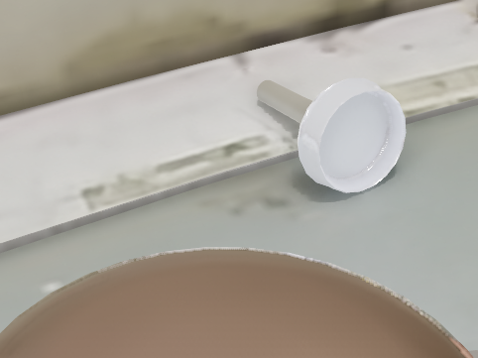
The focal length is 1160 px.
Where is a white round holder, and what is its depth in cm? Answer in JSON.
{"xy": [337, 155], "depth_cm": 55.0}
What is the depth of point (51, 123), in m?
0.60
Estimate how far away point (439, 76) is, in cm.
62.4
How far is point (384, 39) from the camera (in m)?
0.66
